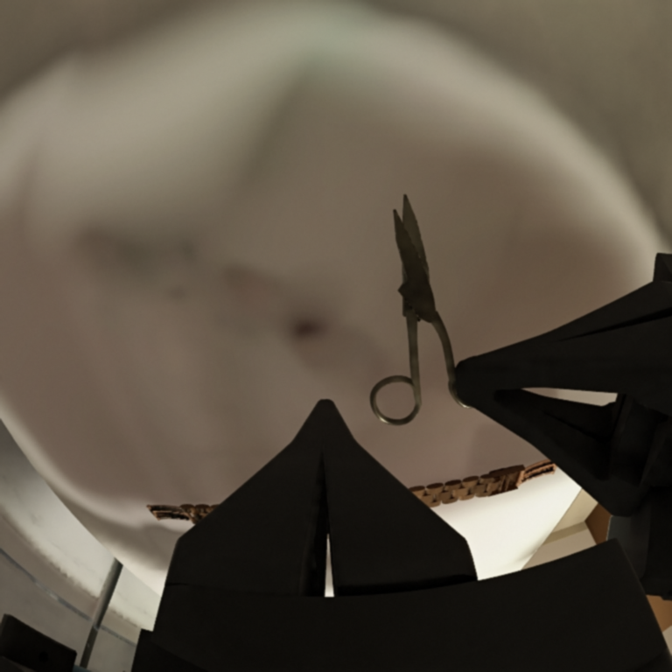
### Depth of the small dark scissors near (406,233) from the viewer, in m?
0.091 meters

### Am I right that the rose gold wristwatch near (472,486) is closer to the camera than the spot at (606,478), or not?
No

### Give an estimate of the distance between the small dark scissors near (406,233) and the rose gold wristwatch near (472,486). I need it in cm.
12.9 centimeters

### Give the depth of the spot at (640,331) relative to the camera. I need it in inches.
2.5 inches

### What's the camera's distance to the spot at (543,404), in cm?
10.4 centimeters

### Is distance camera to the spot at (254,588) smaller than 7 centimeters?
Yes

